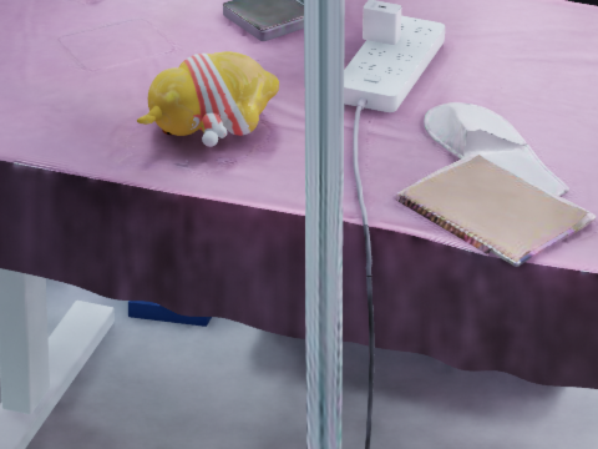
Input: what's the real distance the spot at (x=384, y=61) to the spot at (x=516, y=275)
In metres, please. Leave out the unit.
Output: 0.50
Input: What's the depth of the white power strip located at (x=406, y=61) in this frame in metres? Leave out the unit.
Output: 4.07
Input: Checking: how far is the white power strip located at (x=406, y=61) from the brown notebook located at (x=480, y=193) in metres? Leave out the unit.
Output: 0.33
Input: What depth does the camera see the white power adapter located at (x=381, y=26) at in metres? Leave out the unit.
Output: 4.10
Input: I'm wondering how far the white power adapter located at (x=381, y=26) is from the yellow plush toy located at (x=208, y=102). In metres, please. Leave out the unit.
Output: 0.34
